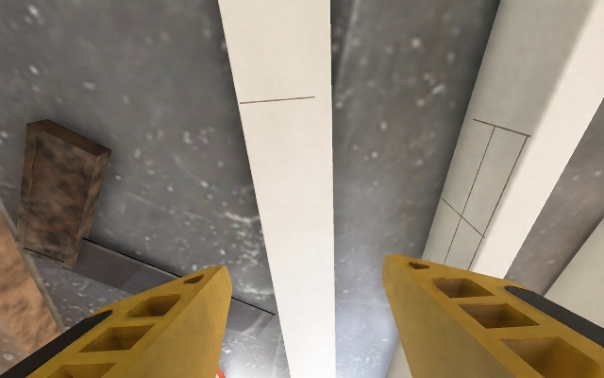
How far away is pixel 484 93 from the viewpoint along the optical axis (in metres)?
0.106

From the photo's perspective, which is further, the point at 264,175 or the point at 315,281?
the point at 315,281

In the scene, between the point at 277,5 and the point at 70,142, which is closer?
the point at 277,5

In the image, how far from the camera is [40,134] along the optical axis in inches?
4.40

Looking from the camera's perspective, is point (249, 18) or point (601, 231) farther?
point (601, 231)

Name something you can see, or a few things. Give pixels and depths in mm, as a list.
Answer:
- try square [62, 167]: 121 mm
- white molding strip [299, 122]: 102 mm

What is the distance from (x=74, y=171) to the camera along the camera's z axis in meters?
0.122

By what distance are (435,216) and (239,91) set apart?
13.5 cm

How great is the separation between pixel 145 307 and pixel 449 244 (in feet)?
0.479

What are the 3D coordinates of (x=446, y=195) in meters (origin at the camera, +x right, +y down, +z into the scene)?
(0.084, 0.004, 0.135)

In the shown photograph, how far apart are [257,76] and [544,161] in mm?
116

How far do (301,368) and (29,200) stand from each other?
0.728ft

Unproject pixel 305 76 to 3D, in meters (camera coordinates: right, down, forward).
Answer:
(0.001, -0.046, 0.094)

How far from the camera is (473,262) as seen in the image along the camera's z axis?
115 millimetres

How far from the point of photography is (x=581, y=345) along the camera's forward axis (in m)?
0.041

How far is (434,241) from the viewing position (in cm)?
14.8

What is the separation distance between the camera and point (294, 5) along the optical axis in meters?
0.083

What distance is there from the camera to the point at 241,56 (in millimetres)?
90
